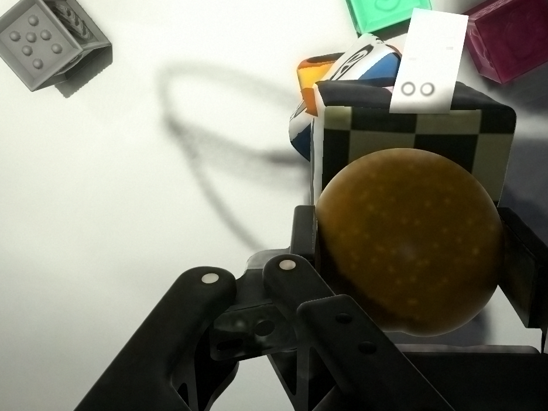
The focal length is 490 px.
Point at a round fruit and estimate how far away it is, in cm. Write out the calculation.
Position in the image: (399, 207)
Opposite edges: (332, 179), (488, 300)
Size in pixels = sqrt((488 - 332)^2 + (300 - 179)^2) = 197 px
Actual size ≈ 5.7 cm
Distance from the camera = focal length * actual size / size in pixels = 490 * 5.7 / 197 = 14.2 cm
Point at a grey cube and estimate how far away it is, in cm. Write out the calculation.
Position in the image: (34, 30)
Opposite edges: (10, 68), (82, 8)
Size in pixels = sqrt((82 - 10)^2 + (68 - 8)^2) = 94 px
Actual size ≈ 7.6 cm
Distance from the camera = focal length * actual size / size in pixels = 490 * 7.6 / 94 = 39.6 cm
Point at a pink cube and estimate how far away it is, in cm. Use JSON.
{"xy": [518, 26], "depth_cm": 35.8}
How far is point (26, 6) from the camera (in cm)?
36.0
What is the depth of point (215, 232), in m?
0.467
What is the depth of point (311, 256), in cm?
13.0
